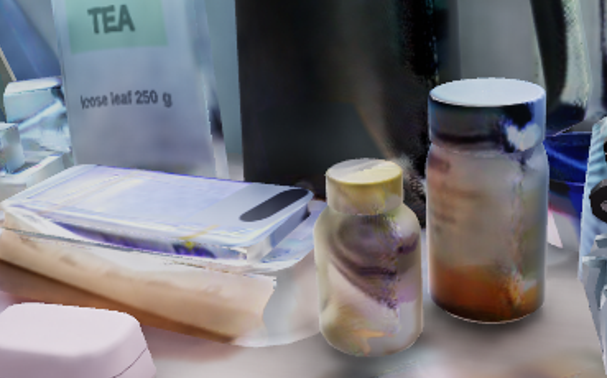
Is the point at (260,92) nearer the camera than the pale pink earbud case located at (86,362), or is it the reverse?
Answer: I'd say the pale pink earbud case located at (86,362).
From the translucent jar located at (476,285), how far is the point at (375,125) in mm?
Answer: Looks like 122 millimeters.
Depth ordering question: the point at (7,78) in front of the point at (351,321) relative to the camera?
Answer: no
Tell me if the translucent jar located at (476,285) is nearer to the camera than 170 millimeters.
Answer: no
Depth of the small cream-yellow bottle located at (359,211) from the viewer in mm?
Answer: 364 millimeters from the camera.
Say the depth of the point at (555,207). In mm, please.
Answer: About 459 millimeters from the camera.
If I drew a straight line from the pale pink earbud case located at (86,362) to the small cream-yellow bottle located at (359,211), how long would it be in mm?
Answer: Around 131 millimeters, point to point.
